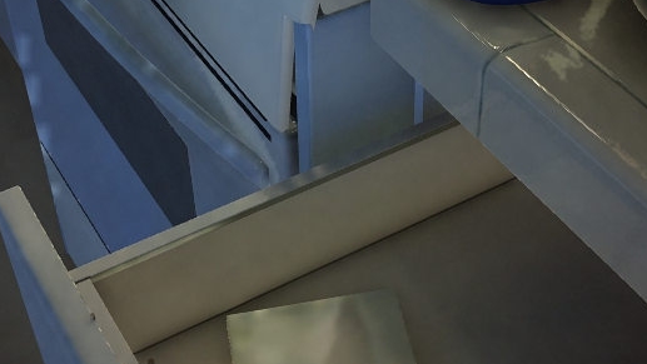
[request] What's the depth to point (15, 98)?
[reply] Point (15, 98) sits about 2.029m away.
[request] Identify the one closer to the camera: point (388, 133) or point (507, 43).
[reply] Going with point (507, 43).
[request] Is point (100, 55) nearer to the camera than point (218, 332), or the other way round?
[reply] Closer: point (218, 332)
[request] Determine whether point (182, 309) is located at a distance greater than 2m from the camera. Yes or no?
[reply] no
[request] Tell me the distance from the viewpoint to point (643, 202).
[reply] Its depth is about 0.480m.
